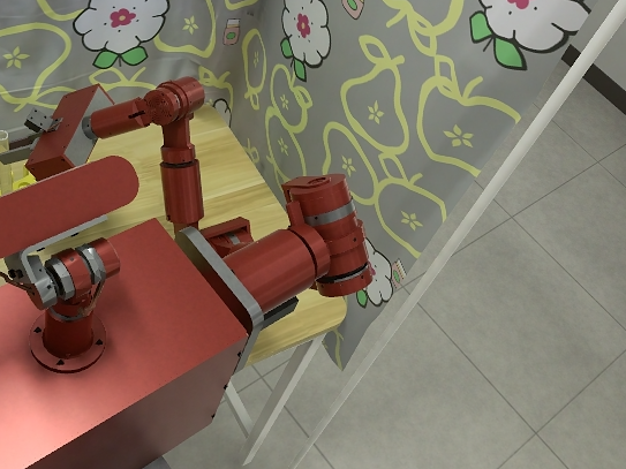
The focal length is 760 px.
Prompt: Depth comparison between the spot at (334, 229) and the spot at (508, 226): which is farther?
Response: The spot at (508, 226).

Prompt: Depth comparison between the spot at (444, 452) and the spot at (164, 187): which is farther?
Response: The spot at (444, 452), I'd say.

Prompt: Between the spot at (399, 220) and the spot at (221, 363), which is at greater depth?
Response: The spot at (399, 220) is more distant.

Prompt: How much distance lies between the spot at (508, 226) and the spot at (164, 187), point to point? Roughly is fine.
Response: Looks like 189 cm.

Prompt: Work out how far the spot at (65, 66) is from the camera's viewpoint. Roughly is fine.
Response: Approximately 141 cm.

